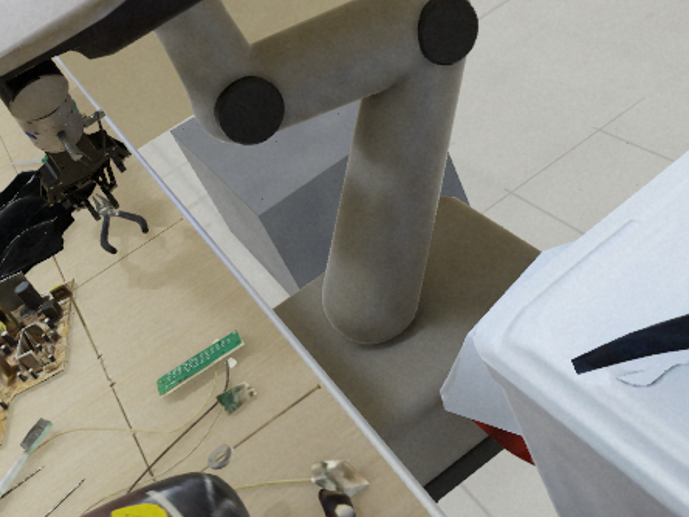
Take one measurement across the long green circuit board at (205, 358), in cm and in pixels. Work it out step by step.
Actual span ≈ 9.5 cm
Edge pixels: (158, 389), (239, 336)
Span in the image = √((239 - 158)² + (389 - 336)²) = 97 px
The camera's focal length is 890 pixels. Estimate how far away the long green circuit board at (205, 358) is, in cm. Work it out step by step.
Depth = focal length · actual span / span in the image = 890 · 9.5 / 97 = 87.2 cm
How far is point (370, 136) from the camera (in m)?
1.492
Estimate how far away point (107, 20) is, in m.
0.765
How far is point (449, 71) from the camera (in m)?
1.453
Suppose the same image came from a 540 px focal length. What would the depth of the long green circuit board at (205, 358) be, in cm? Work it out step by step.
Depth = focal length · actual span / span in the image = 540 · 9.5 / 97 = 52.9 cm
